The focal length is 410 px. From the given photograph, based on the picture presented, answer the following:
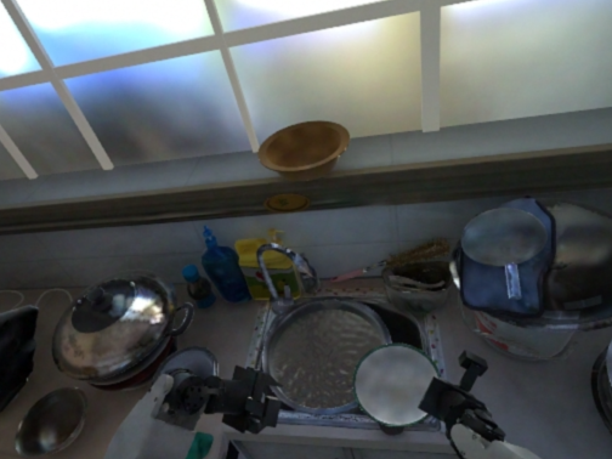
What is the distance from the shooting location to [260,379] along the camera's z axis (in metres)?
0.758

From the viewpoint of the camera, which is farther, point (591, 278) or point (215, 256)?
point (215, 256)

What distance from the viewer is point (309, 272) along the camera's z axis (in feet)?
3.355

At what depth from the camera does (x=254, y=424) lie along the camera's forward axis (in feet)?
2.451

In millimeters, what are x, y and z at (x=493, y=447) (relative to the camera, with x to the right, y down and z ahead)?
(259, 302, 587)

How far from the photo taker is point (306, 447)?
1050mm

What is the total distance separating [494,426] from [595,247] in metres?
0.387

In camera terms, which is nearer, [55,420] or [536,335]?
[536,335]

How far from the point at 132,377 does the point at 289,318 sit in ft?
1.501

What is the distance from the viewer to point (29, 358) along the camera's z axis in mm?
1149

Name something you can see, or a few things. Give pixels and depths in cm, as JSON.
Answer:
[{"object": "large steel domed lid", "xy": [107, 332], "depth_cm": 99.4}, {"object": "steel basin", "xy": [572, 287], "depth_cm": 74.8}, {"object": "white bowl", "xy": [386, 390], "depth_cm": 94.1}]

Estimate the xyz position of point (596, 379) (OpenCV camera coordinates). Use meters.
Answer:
(0.610, 0.314, 0.892)

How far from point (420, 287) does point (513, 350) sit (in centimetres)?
25.7

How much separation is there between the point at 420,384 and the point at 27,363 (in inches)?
42.09

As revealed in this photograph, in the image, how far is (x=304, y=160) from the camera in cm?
112.9

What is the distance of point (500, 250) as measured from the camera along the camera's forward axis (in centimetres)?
80.1

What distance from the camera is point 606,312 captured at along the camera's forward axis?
741 millimetres
